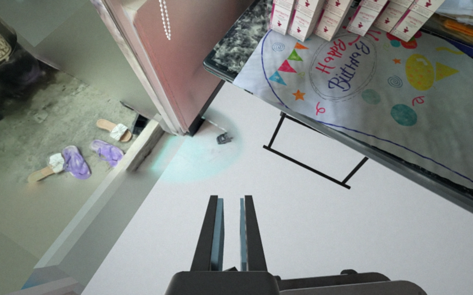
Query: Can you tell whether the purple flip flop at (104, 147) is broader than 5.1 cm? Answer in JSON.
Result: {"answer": true}
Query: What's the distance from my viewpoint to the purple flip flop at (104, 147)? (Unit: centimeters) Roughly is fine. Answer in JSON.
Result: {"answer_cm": 123}
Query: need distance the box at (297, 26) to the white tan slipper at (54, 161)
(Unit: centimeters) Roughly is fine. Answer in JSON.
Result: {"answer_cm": 136}
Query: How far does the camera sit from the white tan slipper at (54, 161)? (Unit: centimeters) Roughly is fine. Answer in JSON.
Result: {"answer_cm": 117}
